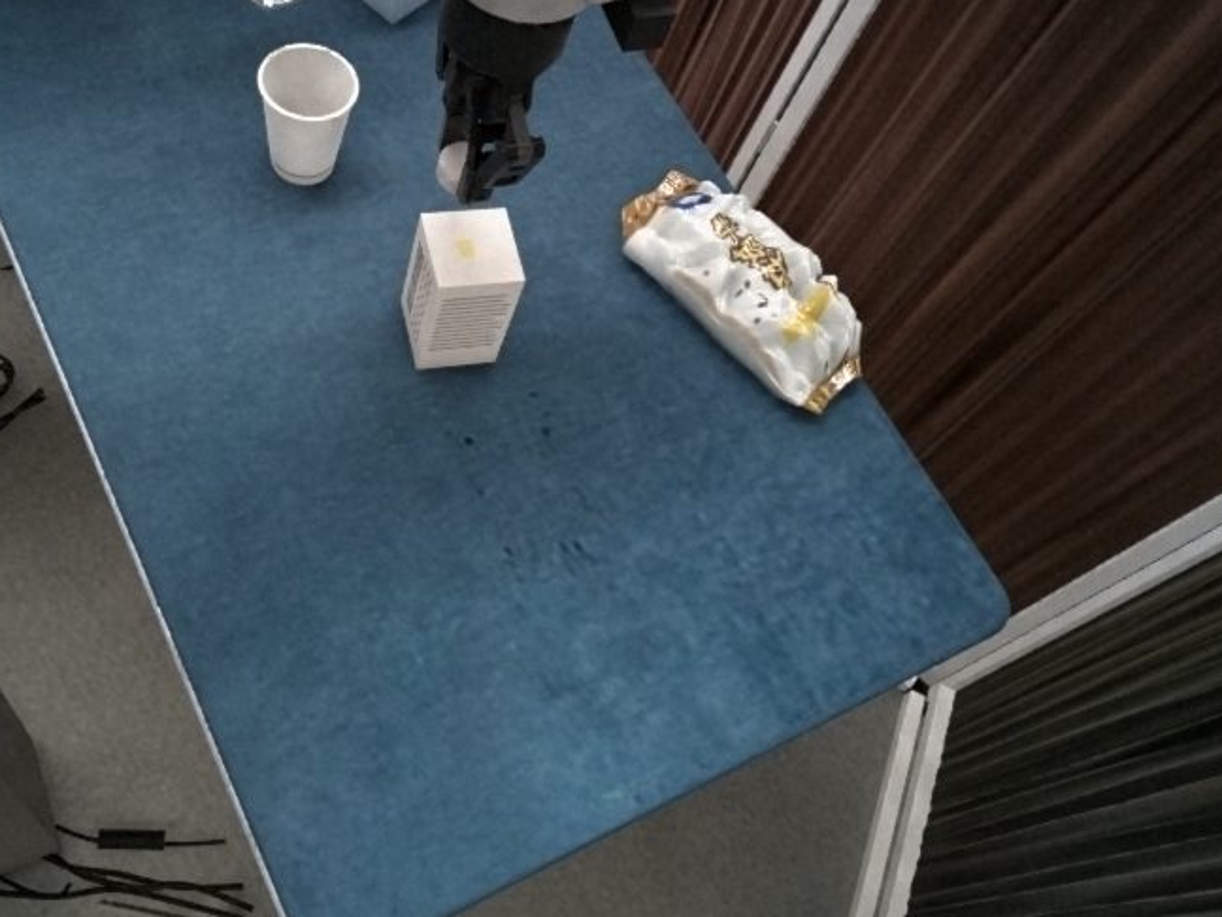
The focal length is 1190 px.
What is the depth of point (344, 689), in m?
0.784
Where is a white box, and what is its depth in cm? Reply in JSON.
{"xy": [472, 282], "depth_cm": 80.9}
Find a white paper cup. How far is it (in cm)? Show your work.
Pixel: (297, 106)
Edges: (301, 43), (324, 179)
Apparent size = √((324 − 301)² + (179 − 43)²) = 138 px
Real size ≈ 10.4 cm
Distance = focal length × real size / apparent size = 1190 × 10.4 / 138 = 89.7 cm
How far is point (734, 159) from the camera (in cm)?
134.1
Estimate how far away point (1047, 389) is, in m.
1.203
